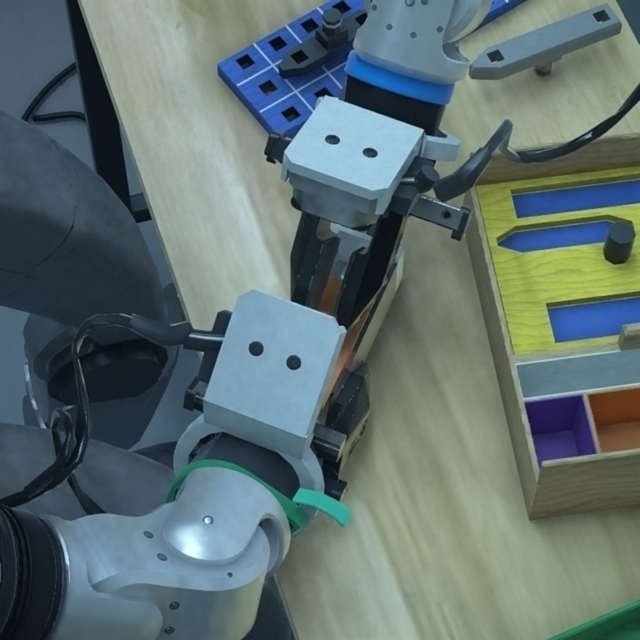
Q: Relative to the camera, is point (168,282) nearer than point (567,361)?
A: No
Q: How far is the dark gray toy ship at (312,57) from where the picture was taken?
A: 40.4 inches
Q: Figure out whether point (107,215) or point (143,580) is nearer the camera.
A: Point (143,580)
